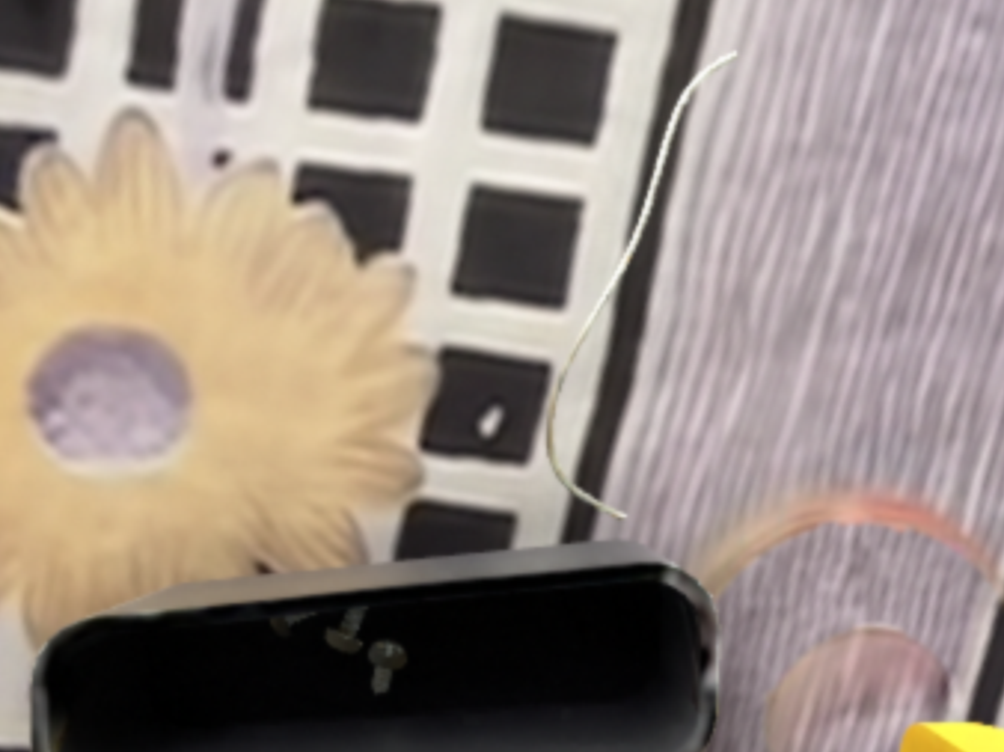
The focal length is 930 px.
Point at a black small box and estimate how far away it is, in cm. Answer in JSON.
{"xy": [536, 634], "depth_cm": 12.5}
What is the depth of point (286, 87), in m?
0.116
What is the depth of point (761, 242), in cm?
12.1
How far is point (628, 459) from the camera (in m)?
0.125
